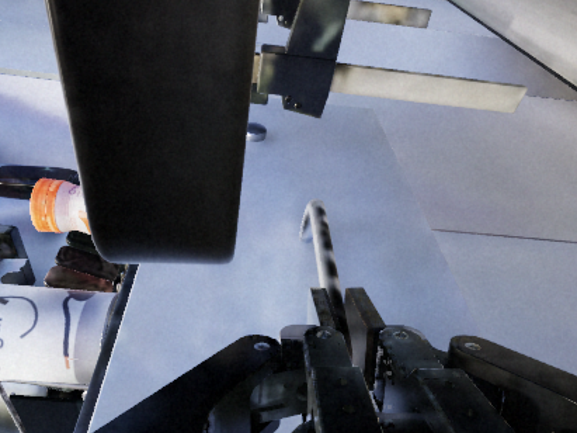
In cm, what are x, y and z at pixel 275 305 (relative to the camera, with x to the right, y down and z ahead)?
(-0.6, 4.2, 19.5)

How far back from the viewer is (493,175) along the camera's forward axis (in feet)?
2.074

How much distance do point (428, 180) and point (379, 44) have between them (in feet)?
2.081

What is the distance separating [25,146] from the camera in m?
1.462

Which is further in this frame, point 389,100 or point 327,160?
point 389,100

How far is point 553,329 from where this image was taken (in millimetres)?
402

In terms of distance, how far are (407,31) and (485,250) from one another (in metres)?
0.942

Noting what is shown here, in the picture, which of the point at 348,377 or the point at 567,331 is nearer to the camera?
the point at 348,377

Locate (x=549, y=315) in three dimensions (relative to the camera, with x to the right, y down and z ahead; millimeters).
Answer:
(247, 96, 416)

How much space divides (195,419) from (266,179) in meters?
0.209

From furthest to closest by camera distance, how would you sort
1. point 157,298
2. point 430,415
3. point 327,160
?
1. point 327,160
2. point 157,298
3. point 430,415

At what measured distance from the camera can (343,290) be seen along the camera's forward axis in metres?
0.211

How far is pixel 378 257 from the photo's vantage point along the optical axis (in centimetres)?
23.5

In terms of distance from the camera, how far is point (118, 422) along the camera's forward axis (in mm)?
81

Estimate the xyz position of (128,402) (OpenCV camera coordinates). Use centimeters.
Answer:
(-5.9, 6.9, 14.6)

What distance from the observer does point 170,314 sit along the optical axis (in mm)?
181

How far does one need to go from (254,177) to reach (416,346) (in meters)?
0.185

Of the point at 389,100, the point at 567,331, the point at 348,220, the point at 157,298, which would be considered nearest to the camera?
the point at 157,298

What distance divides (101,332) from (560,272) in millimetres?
466

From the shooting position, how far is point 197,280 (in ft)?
0.656

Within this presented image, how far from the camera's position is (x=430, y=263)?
239 millimetres

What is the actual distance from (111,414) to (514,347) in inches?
13.88

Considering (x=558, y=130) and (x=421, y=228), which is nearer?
(x=421, y=228)
